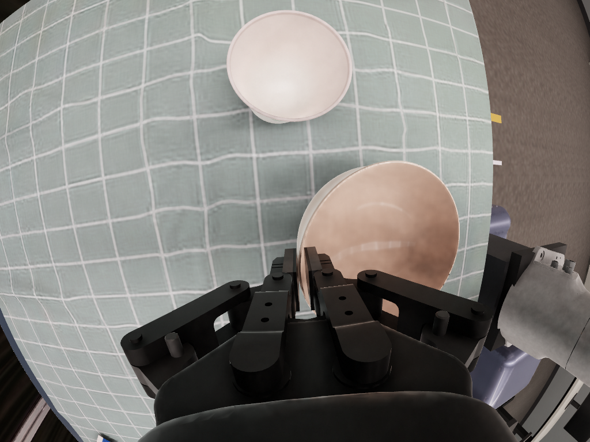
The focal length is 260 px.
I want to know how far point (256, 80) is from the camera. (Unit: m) 0.187 m
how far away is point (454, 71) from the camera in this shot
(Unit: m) 0.224 m
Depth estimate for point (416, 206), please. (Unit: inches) 7.3 in
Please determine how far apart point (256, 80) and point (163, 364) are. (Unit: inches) 7.8 in
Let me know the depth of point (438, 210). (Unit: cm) 16.9 cm
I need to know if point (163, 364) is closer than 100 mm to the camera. yes
